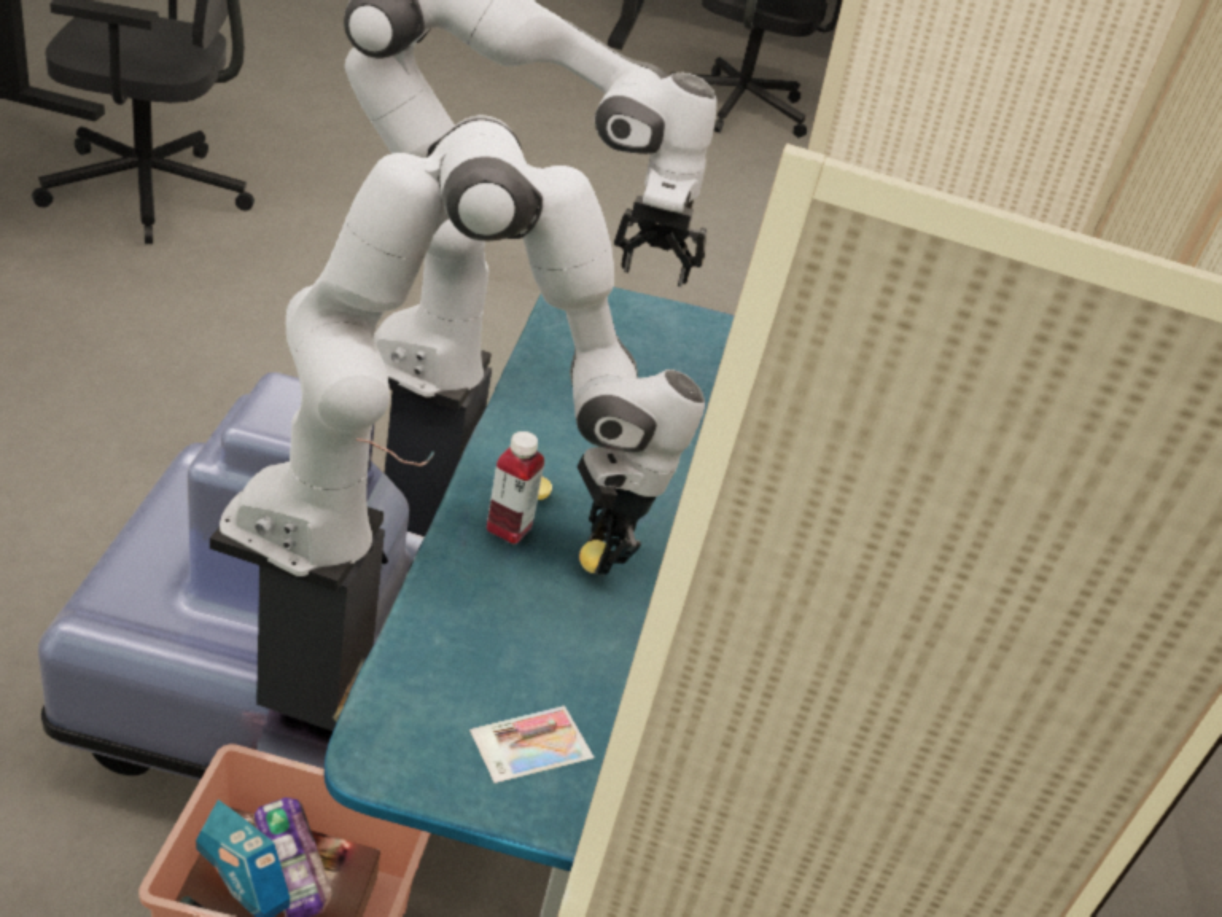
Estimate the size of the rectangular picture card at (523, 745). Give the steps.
Real size ≈ 14.0 cm
Edge pixels: (482, 756), (578, 731)
Size in the image = √((578 − 482)² + (756 − 731)²) = 99 px
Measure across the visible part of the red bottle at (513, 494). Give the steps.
Real size ≈ 7.4 cm
Edge pixels: (491, 491), (537, 499)
Size in the image = √((537 − 491)² + (499 − 491)²) = 47 px
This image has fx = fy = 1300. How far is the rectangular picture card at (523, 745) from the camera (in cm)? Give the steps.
Distance = focal length × real size / size in the image = 1300 × 14.0 / 99 = 183.8 cm
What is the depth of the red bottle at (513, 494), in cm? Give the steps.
Distance = focal length × real size / size in the image = 1300 × 7.4 / 47 = 204.7 cm
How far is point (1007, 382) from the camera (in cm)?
104.2
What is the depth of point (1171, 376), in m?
0.999
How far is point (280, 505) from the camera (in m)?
1.873
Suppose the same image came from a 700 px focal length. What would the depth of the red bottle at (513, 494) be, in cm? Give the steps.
Distance = focal length × real size / size in the image = 700 × 7.4 / 47 = 110.2 cm
